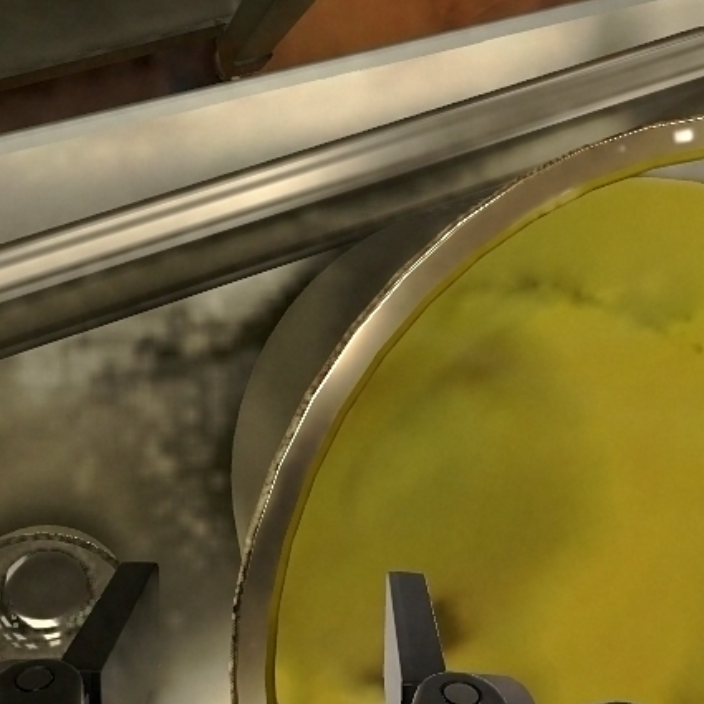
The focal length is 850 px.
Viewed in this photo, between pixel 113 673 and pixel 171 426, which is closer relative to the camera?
pixel 113 673

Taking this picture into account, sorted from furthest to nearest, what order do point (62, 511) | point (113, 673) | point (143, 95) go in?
point (143, 95)
point (62, 511)
point (113, 673)

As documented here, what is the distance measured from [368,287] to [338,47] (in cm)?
95.0

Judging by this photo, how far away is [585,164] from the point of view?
14.9 centimetres

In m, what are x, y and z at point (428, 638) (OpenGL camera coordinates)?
(0.012, -0.044, -0.132)

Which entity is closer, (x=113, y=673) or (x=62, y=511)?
(x=113, y=673)

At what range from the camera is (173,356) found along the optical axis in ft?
0.858

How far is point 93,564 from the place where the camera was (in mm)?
262

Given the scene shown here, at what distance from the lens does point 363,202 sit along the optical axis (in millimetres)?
233

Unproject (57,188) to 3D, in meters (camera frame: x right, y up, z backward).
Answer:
(-0.088, 0.049, -0.249)

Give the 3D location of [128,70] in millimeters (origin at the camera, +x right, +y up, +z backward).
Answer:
(-269, 338, -1000)

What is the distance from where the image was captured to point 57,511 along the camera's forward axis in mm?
260

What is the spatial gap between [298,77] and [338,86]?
0.51 inches

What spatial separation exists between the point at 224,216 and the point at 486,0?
1.013m

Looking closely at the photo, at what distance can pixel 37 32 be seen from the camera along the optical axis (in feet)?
2.683

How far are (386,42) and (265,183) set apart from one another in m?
0.940

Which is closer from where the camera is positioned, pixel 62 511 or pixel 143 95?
pixel 62 511

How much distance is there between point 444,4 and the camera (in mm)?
1092

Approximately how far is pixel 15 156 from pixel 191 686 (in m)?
0.179

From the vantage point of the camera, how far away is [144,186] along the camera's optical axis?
256 mm

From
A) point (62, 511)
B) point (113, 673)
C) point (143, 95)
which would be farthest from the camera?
point (143, 95)

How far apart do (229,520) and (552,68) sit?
0.184 metres

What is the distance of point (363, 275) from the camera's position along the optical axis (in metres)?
0.205
